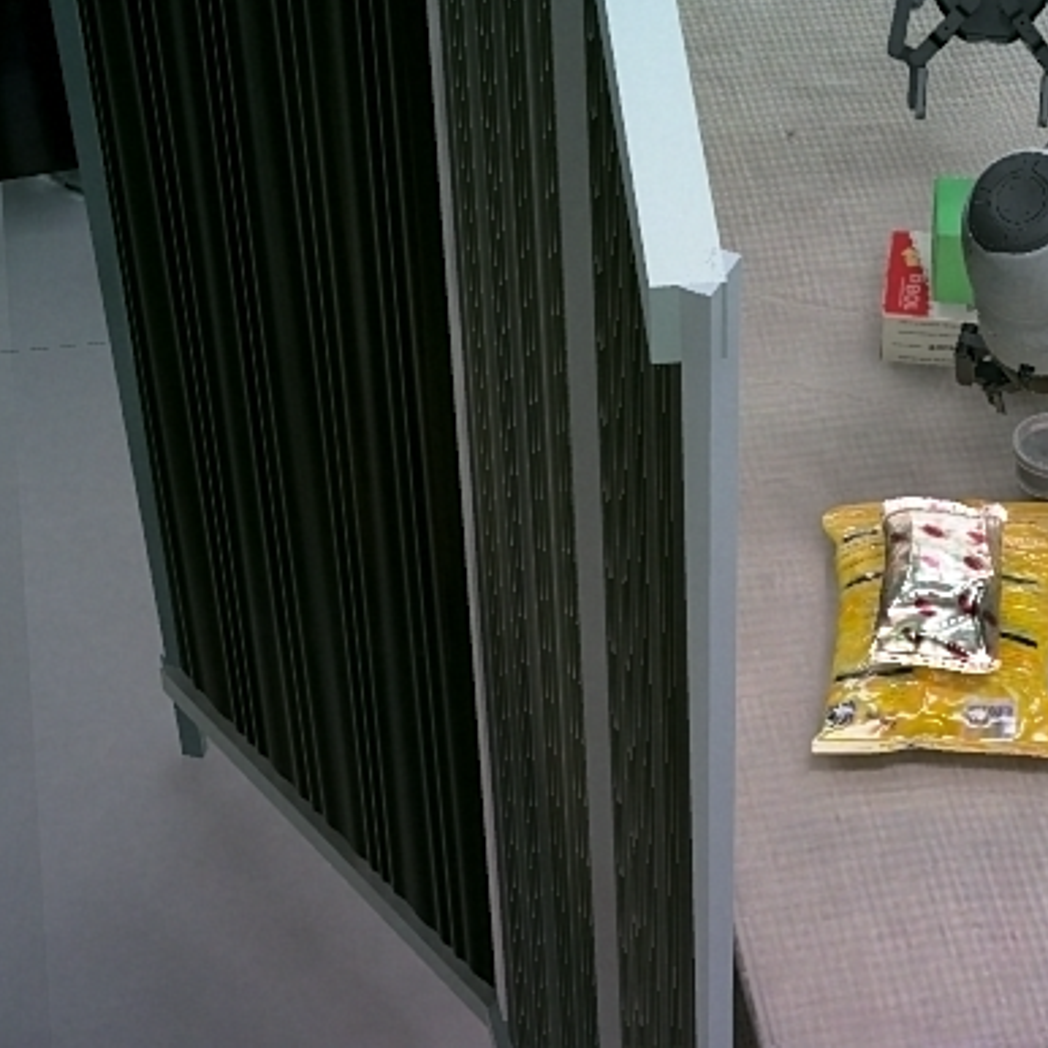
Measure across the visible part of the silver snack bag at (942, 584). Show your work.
True size ≈ 8.2 cm
Edges: (882, 580), (1001, 588)
Size in the image = sqrt((1001 - 882)^2 + (588 - 580)^2) = 119 px
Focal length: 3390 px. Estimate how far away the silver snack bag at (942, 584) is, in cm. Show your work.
Distance from the camera = focal length * true size / size in the image = 3390 * 8.2 / 119 = 233.6 cm
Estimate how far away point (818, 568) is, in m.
2.45
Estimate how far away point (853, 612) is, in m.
2.37
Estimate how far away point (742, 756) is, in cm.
232.0
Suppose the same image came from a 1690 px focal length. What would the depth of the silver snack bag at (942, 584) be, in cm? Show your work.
Distance from the camera = focal length * true size / size in the image = 1690 * 8.2 / 119 = 116.5 cm
